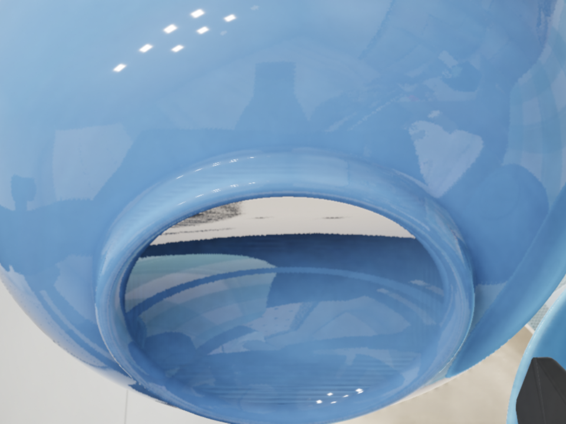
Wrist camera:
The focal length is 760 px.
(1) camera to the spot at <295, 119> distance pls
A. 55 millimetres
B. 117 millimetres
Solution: B.
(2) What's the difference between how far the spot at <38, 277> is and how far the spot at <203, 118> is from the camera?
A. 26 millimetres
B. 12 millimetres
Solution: A.
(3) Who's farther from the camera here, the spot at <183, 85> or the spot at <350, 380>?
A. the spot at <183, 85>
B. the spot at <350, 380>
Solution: B.
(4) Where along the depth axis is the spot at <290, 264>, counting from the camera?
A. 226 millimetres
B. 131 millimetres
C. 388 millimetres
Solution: B.
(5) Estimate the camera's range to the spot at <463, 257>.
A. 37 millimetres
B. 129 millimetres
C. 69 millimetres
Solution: B.
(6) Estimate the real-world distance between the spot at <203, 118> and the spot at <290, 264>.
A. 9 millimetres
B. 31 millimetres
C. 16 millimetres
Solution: B.
